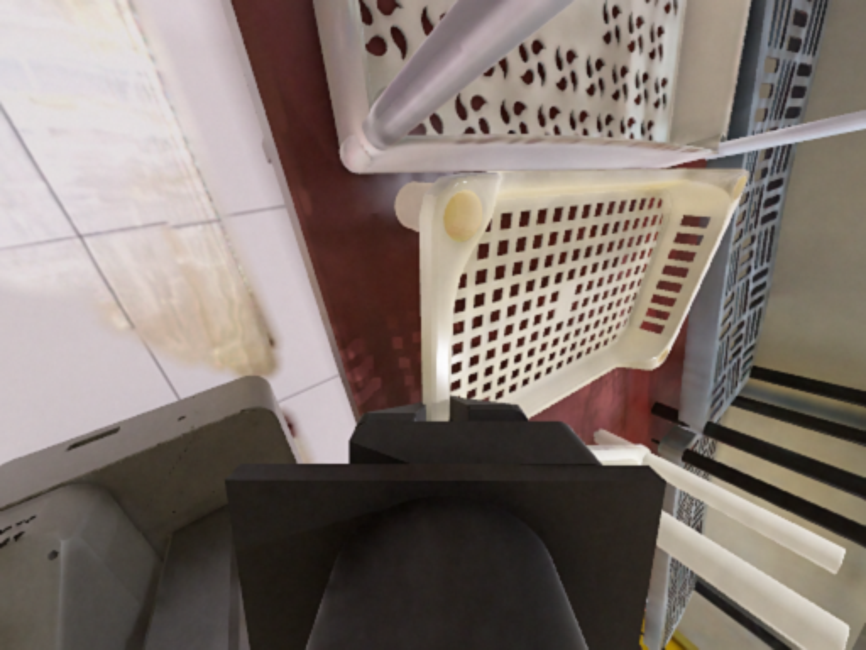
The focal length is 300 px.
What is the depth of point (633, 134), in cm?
27.7
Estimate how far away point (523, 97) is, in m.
0.200
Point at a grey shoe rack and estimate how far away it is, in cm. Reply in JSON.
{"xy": [707, 383], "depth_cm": 38.0}
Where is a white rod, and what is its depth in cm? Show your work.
Location: (750, 588)
Endpoints: (737, 604), (758, 570)
Size in pixels = sqrt((758 - 737)**2 + (604 - 570)**2) = 40 px
Real size ~ 1.9 cm
Depth = focal length * real size / size in pixels = 300 * 1.9 / 40 = 14.2 cm
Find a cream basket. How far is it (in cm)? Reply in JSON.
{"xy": [471, 203], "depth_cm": 11.0}
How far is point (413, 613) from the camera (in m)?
0.046
